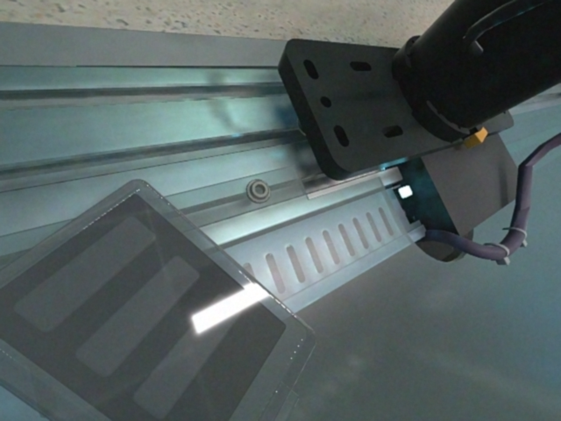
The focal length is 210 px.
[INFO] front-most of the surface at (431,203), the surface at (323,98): the surface at (323,98)
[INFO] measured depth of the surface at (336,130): 96 mm
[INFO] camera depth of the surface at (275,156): 108 mm
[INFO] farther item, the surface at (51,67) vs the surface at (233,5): the surface at (233,5)
